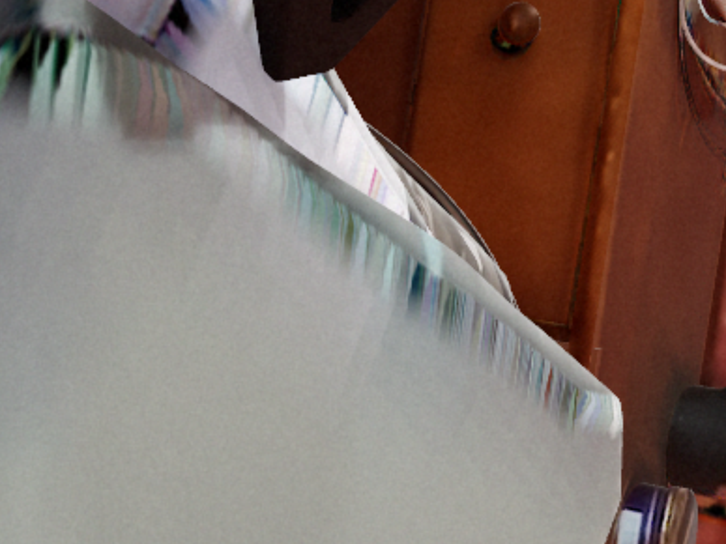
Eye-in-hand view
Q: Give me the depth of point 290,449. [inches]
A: 9.2 in
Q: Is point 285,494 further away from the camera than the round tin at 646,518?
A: No
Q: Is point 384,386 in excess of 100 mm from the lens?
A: Yes
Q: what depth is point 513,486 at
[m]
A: 0.311 m
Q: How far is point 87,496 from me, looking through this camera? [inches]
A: 7.4 in
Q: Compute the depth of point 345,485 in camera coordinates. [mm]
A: 248 mm
